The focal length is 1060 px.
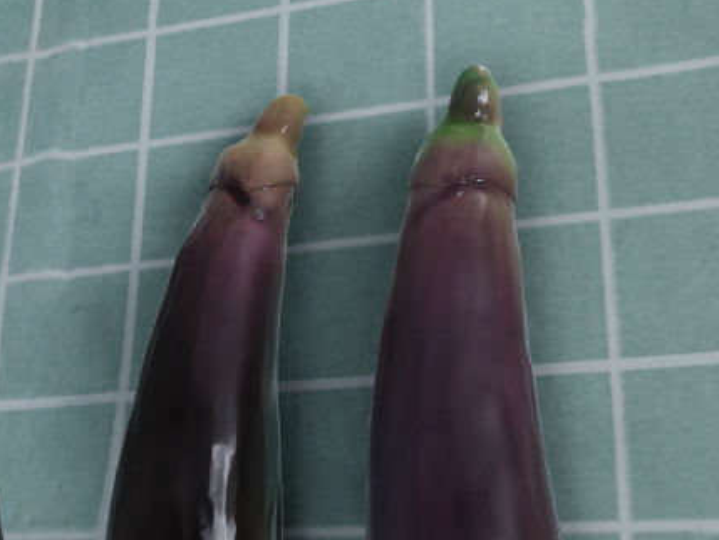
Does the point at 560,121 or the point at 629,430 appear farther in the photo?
the point at 560,121

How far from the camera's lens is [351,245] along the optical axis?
30.1cm

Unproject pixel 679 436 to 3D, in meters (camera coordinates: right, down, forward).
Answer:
(0.077, 0.040, 0.254)

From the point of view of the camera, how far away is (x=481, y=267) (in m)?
0.25

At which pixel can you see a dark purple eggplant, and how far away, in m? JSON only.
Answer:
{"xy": [217, 366], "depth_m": 0.264}

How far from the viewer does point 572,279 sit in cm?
27.4

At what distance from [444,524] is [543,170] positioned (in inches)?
4.13

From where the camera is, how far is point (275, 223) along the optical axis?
0.942ft

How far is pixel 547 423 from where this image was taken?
0.27 m

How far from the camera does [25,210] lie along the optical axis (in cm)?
34.6

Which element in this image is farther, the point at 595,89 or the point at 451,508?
the point at 595,89

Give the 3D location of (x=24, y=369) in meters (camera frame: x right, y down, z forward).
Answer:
(-0.102, 0.030, 0.331)

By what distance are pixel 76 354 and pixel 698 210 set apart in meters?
0.18

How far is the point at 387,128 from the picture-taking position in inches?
12.06

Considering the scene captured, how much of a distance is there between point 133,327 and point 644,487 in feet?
0.51

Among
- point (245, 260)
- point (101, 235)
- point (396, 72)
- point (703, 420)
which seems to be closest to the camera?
point (703, 420)

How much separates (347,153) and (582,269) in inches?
3.08

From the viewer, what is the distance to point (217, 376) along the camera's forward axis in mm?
263
